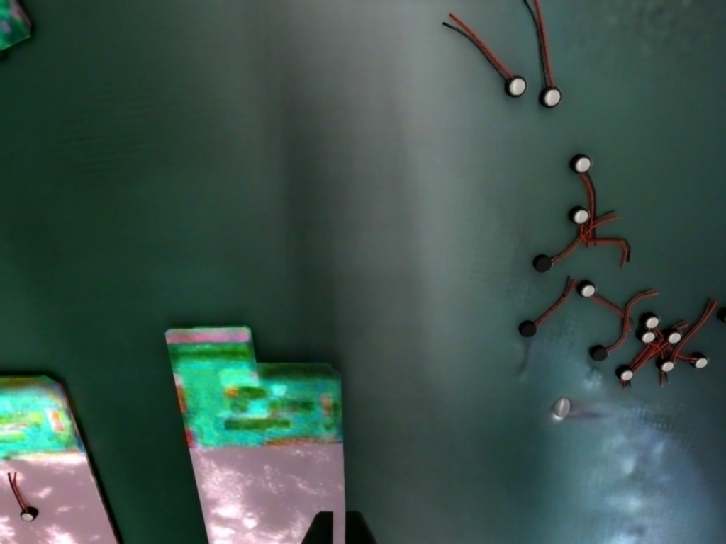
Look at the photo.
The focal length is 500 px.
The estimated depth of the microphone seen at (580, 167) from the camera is 10.1 cm.
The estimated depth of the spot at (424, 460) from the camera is 13.8 cm.
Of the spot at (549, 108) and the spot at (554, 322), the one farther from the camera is the spot at (554, 322).
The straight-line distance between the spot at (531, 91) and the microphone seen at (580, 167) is 1.8 cm.
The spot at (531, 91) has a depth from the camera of 9.7 cm.
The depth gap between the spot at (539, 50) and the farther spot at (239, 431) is 3.3 cm.
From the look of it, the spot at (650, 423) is 13.5 cm from the camera.
